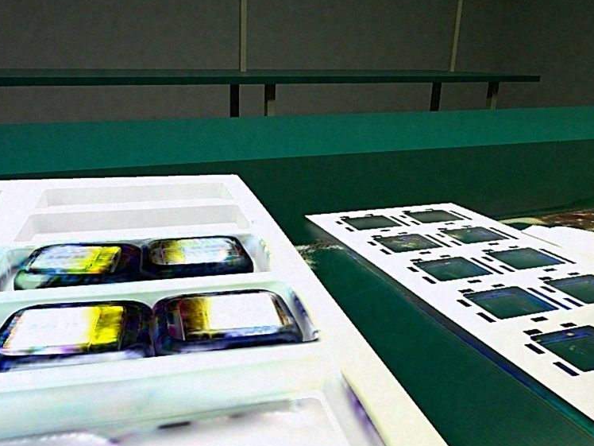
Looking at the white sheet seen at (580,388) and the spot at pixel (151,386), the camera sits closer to the spot at pixel (151,386).
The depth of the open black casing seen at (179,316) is 7.2 inches.
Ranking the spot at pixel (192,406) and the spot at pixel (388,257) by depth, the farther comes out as the spot at pixel (388,257).
